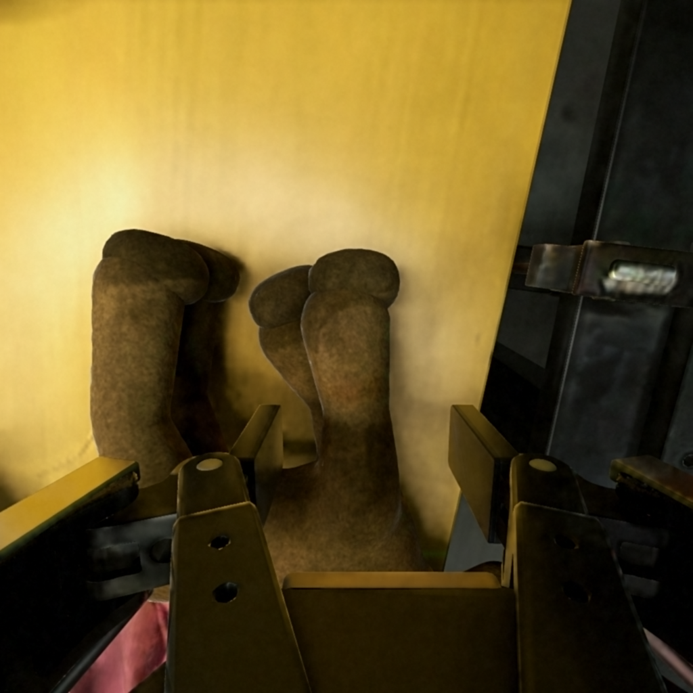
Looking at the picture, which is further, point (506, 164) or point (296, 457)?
point (296, 457)

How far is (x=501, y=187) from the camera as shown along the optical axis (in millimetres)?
151

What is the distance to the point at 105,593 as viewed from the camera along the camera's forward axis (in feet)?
0.233

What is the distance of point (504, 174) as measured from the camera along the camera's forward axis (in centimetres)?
15.0

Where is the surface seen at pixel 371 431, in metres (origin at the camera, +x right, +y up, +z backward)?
(0.008, -0.026, -0.120)

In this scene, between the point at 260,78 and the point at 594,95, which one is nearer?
the point at 260,78

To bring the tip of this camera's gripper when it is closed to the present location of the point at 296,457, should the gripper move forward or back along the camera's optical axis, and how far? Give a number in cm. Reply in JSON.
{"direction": "forward", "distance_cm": 5.0}

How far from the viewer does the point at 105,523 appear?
0.070m

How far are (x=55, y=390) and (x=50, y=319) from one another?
0.033 m

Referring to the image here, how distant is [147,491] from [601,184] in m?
0.182

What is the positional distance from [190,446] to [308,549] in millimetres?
58

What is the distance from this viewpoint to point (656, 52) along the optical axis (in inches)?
5.45

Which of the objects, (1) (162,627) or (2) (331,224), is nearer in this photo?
(2) (331,224)

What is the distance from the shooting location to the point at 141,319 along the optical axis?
0.114 meters

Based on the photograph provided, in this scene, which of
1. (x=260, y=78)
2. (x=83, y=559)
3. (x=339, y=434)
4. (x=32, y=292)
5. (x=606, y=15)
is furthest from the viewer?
(x=606, y=15)

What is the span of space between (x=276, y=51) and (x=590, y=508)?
0.174 metres

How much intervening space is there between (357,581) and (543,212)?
0.952 metres

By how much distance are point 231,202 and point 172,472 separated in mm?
111

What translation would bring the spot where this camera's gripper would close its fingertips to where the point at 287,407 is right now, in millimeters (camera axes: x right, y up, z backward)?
(-33, 0, -45)

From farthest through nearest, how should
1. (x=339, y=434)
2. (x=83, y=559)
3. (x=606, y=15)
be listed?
(x=606, y=15) > (x=339, y=434) > (x=83, y=559)

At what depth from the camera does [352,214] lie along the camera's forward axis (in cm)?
15.6

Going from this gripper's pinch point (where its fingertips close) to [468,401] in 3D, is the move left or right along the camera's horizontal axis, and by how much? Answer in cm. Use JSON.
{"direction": "right", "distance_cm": 4.8}

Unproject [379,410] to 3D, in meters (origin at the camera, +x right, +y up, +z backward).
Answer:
(0.010, -0.020, -0.123)

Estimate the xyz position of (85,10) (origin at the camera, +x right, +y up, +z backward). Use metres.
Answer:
(-0.097, 0.125, -0.144)

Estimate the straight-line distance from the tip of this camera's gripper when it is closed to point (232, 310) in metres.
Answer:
0.079

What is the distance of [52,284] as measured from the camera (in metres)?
0.166

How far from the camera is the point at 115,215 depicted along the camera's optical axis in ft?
0.522
